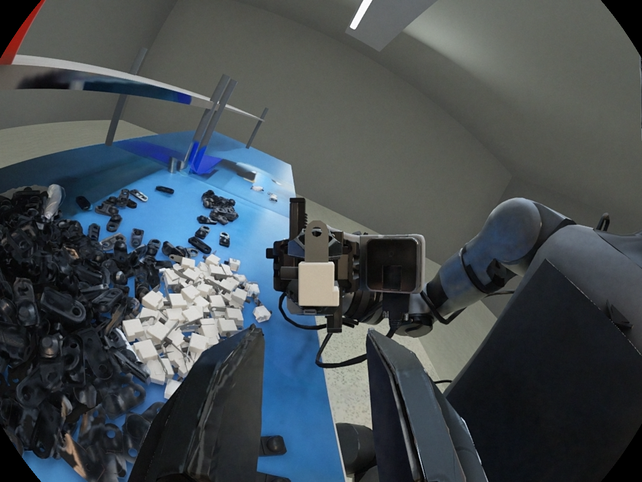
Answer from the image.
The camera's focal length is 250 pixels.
<question>which direction should the robot hand go, and how much, to face the point at (575, 302) straight on
(a) right: 16.2 centimetres, down: 1.6 centimetres
(b) left: 16.2 centimetres, down: 1.6 centimetres</question>
<answer>(a)</answer>
<question>For the point at (363, 316), what's the left/right correction for the gripper?
(a) right: 5.5 centimetres
(b) left: 5.5 centimetres</question>
<answer>(a)</answer>
<question>Looking at the image, does the point at (290, 303) sit to the right of the end effector?
(a) No
(b) Yes</question>
<answer>(a)</answer>
<question>From the tips of the fingers, how far forward along the approach axis is the point at (575, 302)?</question>
<answer>1.7 centimetres</answer>
<question>With 6 centimetres more along my pointing direction, would I still be short of the point at (290, 303)?
(a) Yes
(b) No</question>
<answer>(b)</answer>
<question>if the hand moves 38 centimetres straight ahead, does it still fall short of the point at (363, 316)
(a) Yes
(b) No</question>
<answer>(b)</answer>
<question>Is the white insert seen at (314, 268) less than 5 centimetres from the gripper's fingertips?
(a) Yes
(b) No</question>
<answer>(a)</answer>
